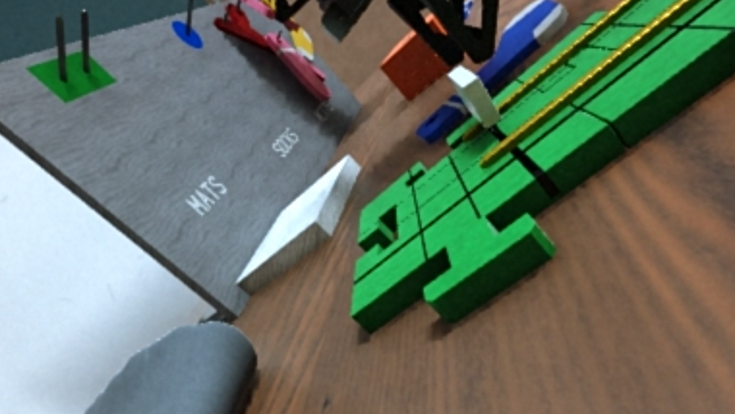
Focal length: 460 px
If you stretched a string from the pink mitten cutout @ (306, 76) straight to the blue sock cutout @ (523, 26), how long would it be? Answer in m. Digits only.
0.44
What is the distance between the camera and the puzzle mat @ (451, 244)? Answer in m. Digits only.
0.19
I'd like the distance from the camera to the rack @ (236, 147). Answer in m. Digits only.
0.57
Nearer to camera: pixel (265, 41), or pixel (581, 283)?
pixel (581, 283)
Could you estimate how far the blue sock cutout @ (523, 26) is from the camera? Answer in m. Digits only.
0.42
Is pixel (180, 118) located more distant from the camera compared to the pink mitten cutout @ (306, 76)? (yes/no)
no
